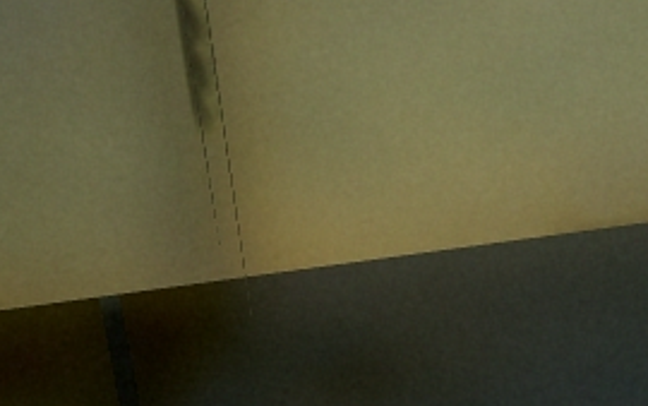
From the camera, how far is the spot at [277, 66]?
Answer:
I'd say 1.94 m.
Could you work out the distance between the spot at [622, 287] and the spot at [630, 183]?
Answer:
Around 0.14 m.
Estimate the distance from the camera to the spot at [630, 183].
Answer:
The spot at [630, 183] sits about 2.07 m away.
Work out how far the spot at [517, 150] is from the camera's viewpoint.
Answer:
It's 2.03 m away.
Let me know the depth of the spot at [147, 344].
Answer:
Roughly 2.13 m.
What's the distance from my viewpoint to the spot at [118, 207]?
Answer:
It's 2.02 m away.
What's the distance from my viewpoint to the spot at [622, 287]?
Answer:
That's 2.16 m.
